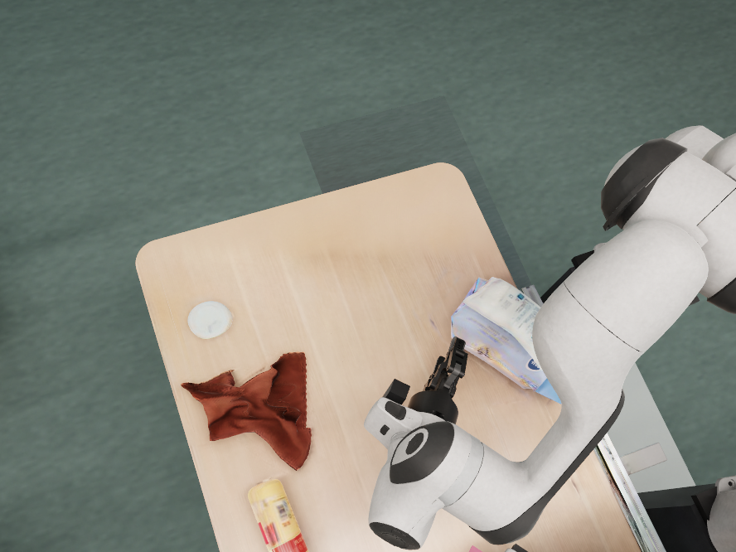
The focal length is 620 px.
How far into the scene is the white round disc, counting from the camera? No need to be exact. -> Roughly 46 in.
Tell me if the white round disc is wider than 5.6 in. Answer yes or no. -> No.
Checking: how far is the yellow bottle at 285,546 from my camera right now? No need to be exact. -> Roughly 40 in.
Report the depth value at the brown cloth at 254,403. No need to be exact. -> Roughly 44 in.
